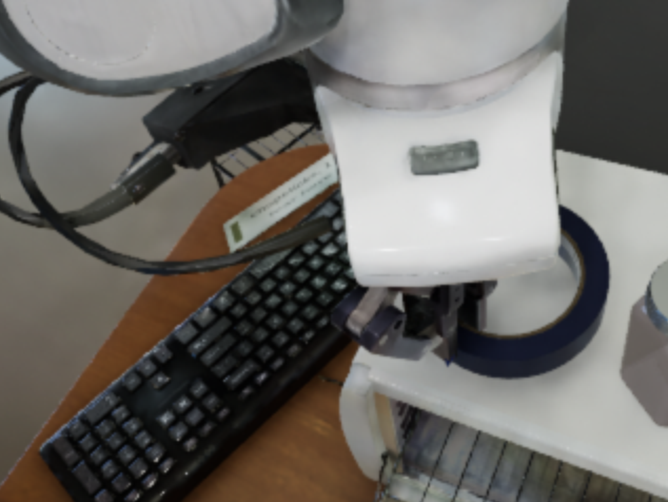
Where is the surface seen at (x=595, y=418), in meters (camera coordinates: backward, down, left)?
(-0.450, 0.096, -0.147)

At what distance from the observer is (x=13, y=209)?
1.009ft

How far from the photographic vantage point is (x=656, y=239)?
0.512 meters

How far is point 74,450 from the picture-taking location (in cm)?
68.7

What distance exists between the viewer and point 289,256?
0.781 metres

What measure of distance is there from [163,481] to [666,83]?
1.634 m

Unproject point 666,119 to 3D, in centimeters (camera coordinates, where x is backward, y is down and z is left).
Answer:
(-182.4, -28.9, -73.9)

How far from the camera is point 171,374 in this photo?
2.368 feet

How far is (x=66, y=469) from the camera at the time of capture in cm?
68.1

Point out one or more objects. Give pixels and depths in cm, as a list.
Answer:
- flat white strip (258, 214): 83.0 cm
- jar (666, 395): 40.7 cm
- blue tape roll (523, 349): 42.4 cm

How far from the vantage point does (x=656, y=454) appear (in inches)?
17.07

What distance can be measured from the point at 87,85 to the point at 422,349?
0.223m

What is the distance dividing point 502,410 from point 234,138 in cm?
24.0

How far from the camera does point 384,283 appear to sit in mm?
249
